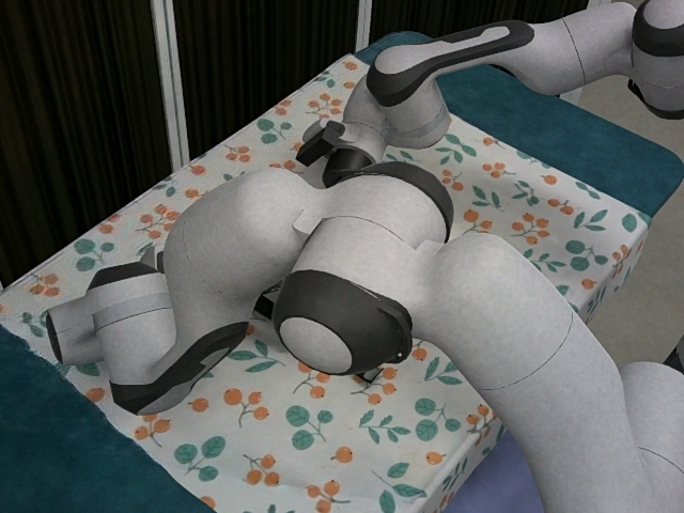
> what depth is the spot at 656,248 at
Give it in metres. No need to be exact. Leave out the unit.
2.5
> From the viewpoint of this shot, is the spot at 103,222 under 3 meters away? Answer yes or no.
yes
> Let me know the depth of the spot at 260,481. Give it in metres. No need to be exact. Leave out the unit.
1.2
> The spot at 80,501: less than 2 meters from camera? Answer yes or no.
yes
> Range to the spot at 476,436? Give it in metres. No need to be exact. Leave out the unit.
1.2
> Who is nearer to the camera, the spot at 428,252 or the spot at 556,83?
spot at 428,252
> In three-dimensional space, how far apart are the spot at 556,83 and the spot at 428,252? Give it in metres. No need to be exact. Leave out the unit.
0.7
